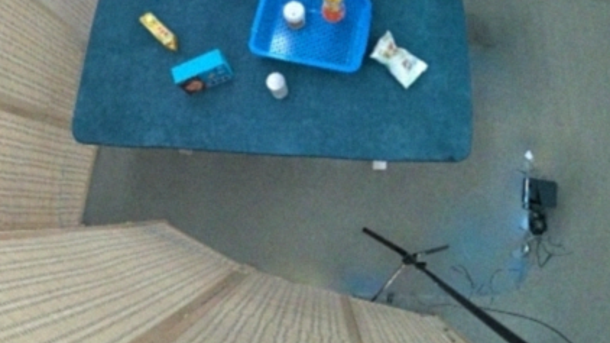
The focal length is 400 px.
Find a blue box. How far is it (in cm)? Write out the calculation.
Location: (217, 70)
Edge pixels: (175, 83), (227, 62)
Apparent span = √((227 − 175)² + (83 − 62)²) = 56 px
Actual span ≈ 17.7 cm
Depth = focal length × actual span / apparent span = 400 × 17.7 / 56 = 126.4 cm
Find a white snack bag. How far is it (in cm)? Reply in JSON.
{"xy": [395, 55], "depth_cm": 119.8}
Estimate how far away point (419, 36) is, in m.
1.257
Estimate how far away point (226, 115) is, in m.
1.295
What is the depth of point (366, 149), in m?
1.203
